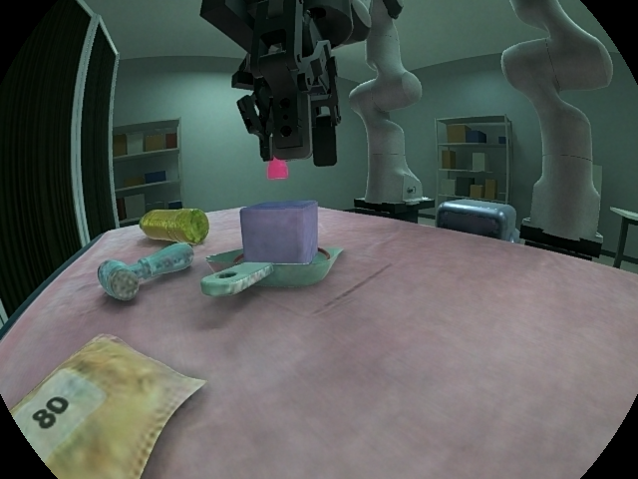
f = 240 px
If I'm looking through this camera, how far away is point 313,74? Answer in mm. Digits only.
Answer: 126
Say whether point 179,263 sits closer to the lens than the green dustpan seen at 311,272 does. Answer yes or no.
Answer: no
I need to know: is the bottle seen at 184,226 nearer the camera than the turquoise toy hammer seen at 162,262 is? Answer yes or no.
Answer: no
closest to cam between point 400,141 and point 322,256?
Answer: point 322,256
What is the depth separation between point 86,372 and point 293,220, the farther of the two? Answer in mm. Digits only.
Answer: 162
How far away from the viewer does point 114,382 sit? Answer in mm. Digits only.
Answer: 72
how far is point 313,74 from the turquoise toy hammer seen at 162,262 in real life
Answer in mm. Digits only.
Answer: 242
